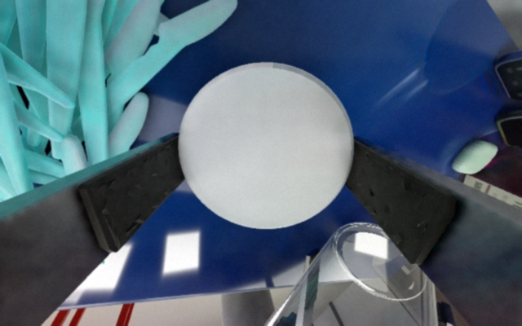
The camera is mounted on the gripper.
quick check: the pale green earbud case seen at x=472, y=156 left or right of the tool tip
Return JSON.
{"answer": "right"}
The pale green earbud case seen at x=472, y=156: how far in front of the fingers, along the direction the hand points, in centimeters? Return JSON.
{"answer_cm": 12.0}
